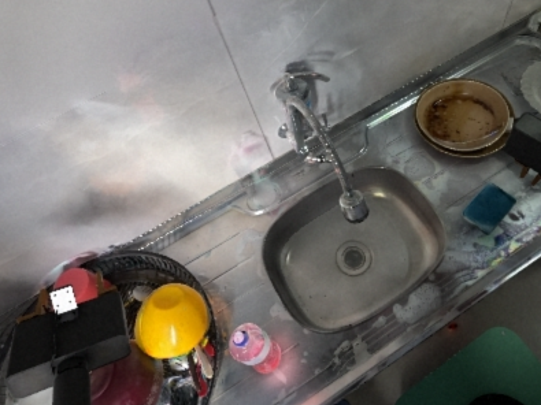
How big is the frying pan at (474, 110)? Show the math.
Physical size: about 21.4 cm
Edges: (427, 136), (498, 93)
Size in pixels = sqrt((498 - 427)^2 + (136 - 93)^2) = 83 px
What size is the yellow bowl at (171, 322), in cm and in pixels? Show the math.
Physical size: about 13.3 cm
Edges: (146, 298), (194, 345)
Size in pixels = sqrt((194 - 146)^2 + (345 - 298)^2) = 67 px
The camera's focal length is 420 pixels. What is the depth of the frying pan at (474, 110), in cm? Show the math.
Depth = focal length * physical size / size in pixels = 420 * 21.4 / 83 = 108.3 cm
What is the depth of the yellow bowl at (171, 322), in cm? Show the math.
Depth = focal length * physical size / size in pixels = 420 * 13.3 / 67 = 83.4 cm
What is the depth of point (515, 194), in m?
0.982
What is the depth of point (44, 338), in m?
0.569
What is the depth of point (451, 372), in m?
1.353
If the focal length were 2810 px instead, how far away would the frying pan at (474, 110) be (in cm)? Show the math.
Depth = focal length * physical size / size in pixels = 2810 * 21.4 / 83 = 724.5 cm
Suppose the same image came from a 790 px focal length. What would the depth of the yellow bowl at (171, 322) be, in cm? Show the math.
Depth = focal length * physical size / size in pixels = 790 * 13.3 / 67 = 156.8 cm
